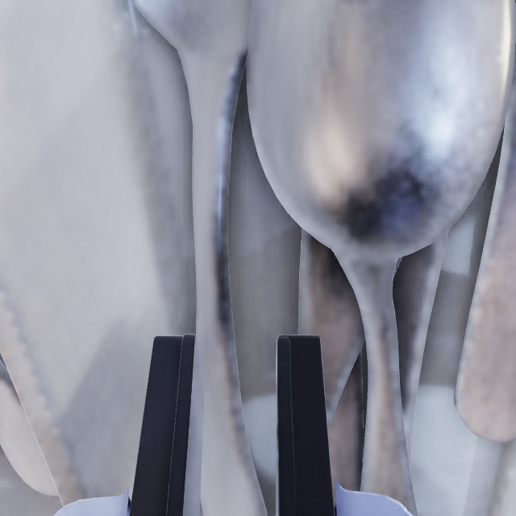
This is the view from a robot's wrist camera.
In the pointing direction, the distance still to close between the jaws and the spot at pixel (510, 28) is 0.006 m.
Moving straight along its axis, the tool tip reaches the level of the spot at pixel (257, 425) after 0.018 m.
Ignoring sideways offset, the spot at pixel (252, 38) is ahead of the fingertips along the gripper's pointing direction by 0.021 m.
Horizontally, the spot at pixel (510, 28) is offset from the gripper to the right.
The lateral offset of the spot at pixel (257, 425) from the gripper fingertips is 0.003 m right.
